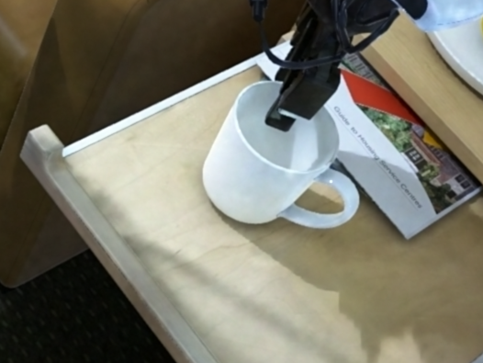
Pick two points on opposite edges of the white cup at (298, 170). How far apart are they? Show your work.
Real size ≈ 12.3 cm
Opposite edges: (220, 131), (358, 200)
Size in pixels = √((358 - 220)² + (200 - 131)²) = 154 px
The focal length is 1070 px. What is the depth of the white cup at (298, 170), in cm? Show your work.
Depth = focal length · real size / size in pixels = 1070 · 12.3 / 154 = 85.5 cm
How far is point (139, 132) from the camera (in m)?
0.947
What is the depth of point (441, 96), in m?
1.030
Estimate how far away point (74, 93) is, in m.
1.180
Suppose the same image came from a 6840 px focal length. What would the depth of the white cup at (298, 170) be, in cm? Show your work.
Depth = focal length · real size / size in pixels = 6840 · 12.3 / 154 = 546.3 cm
